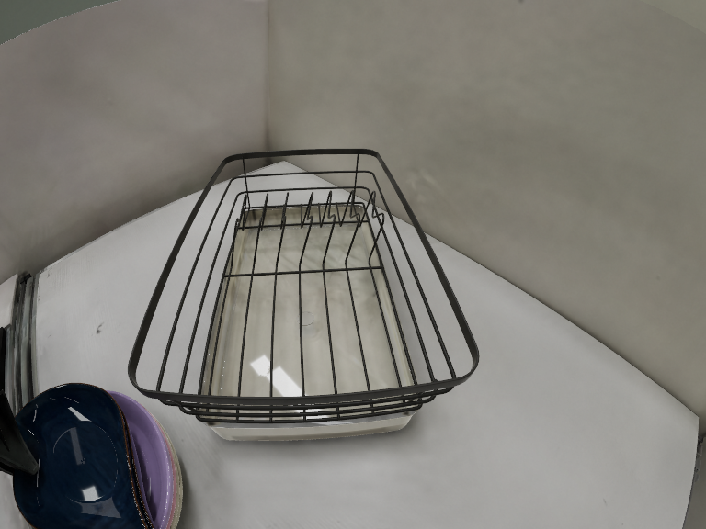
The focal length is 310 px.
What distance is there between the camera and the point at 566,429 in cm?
26.9

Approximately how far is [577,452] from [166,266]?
48.9cm

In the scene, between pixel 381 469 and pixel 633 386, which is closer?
pixel 381 469

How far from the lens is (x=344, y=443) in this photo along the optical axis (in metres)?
0.274

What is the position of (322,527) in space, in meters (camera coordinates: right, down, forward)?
(-0.028, 0.240, 0.205)

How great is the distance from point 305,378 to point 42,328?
48.2 cm

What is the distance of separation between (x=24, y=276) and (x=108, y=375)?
19.64 inches

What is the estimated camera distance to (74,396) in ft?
0.677

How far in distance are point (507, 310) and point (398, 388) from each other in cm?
32.0

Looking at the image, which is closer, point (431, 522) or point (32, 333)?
point (431, 522)

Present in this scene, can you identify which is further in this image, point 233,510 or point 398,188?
point 398,188

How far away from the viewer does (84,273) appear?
1.416 ft

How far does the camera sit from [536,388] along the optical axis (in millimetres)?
316

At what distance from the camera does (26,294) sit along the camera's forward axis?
0.382 meters

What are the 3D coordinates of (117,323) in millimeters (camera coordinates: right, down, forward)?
(-355, 89, 359)

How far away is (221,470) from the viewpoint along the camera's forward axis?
23.8 centimetres

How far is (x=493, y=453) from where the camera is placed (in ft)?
0.853

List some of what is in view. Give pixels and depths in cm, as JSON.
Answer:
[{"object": "dark plate", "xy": [134, 462], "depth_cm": 17.2}]
